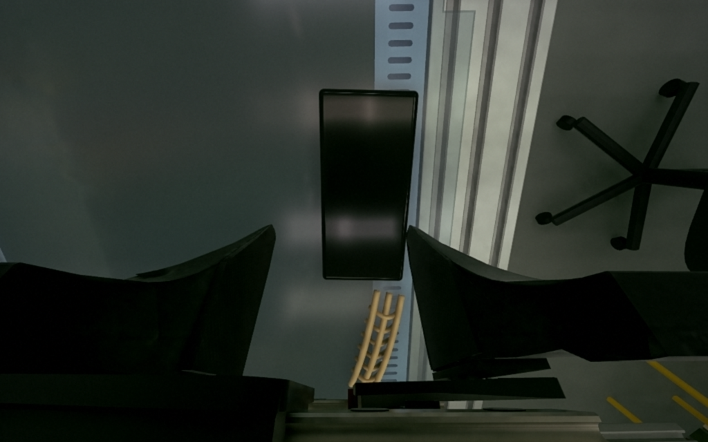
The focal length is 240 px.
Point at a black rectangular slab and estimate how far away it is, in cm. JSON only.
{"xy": [354, 198], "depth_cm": 19.5}
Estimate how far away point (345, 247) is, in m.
0.208
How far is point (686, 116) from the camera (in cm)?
89.9
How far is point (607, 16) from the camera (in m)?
0.808
